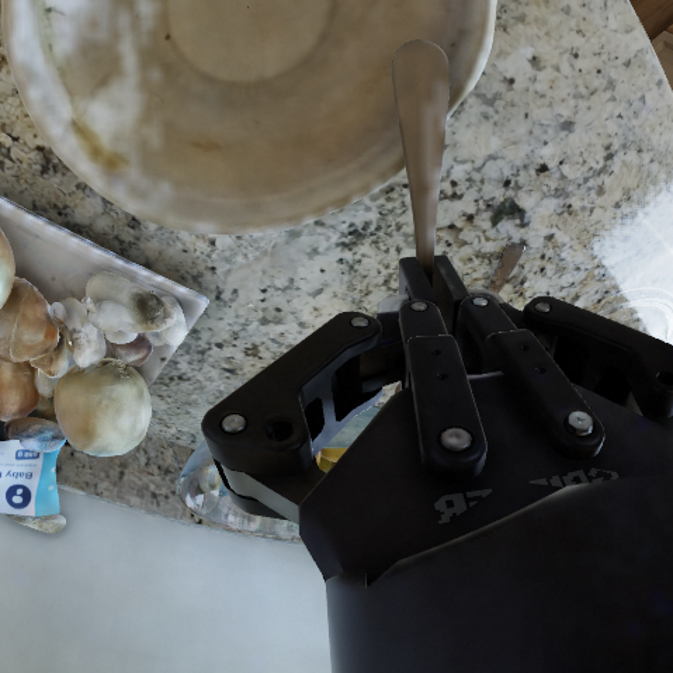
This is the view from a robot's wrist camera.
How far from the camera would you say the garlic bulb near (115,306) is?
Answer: 275 millimetres.
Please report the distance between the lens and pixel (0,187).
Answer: 240 millimetres.
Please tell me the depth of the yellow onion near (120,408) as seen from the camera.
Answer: 320 millimetres.
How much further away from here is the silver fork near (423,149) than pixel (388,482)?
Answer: 61 millimetres.
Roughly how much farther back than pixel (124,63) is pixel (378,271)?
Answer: 161 millimetres.
